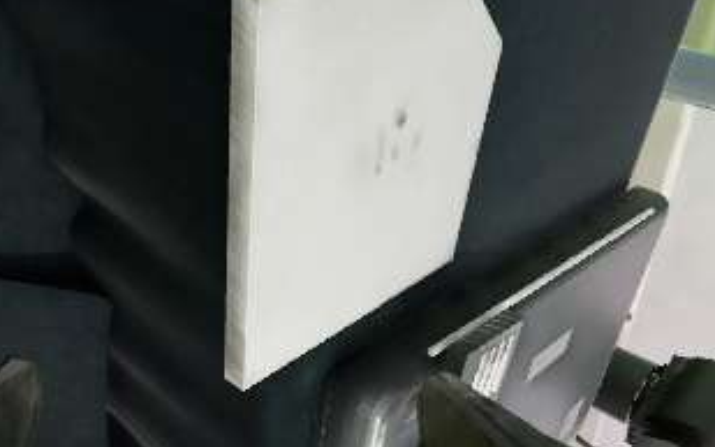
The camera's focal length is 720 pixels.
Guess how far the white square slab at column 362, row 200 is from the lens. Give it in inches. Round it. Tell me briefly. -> Roughly 10 in.
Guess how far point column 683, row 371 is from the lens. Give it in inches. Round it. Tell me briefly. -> Roughly 26 in.
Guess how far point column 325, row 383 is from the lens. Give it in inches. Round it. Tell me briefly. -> Roughly 11 in.
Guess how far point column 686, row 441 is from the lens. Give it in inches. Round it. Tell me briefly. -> Roughly 25 in.
